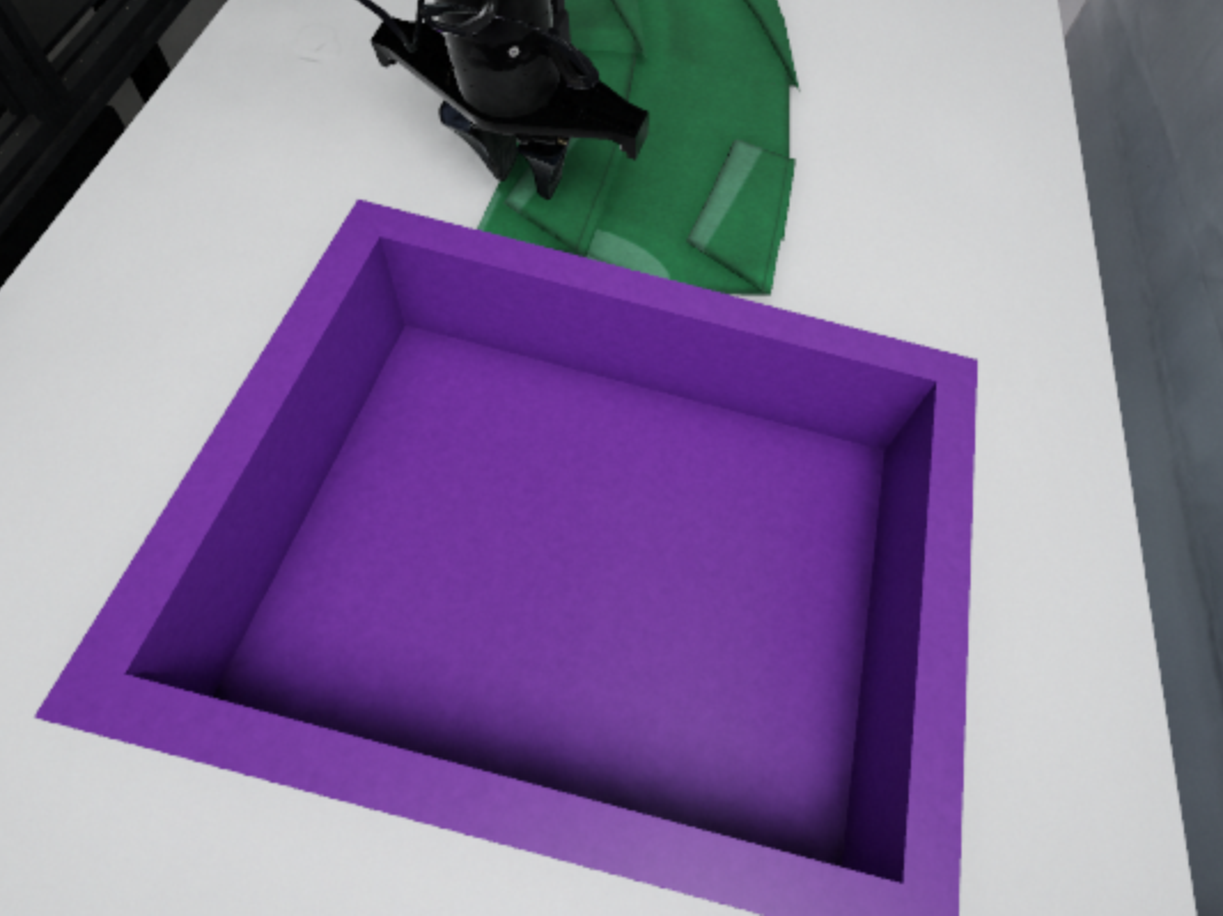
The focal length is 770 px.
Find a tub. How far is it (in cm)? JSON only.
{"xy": [588, 480], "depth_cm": 43.6}
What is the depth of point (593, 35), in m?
0.614
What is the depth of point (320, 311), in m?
0.381
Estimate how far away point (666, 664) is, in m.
0.392
